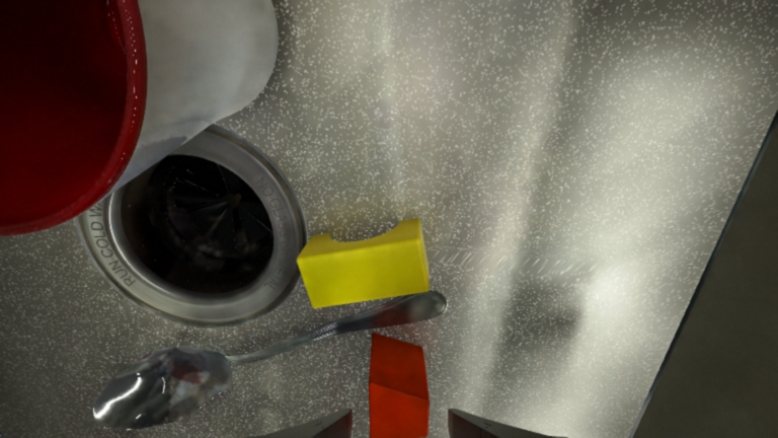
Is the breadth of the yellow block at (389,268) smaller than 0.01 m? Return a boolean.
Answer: False
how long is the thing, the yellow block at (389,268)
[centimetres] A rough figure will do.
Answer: Roughly 6 cm.
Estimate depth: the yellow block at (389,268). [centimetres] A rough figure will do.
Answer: Roughly 18 cm.
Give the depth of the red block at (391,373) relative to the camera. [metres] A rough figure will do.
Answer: Roughly 0.20 m.
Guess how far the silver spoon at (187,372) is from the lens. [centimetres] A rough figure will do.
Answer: Roughly 24 cm.
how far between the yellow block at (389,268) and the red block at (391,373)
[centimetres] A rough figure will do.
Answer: Roughly 6 cm.
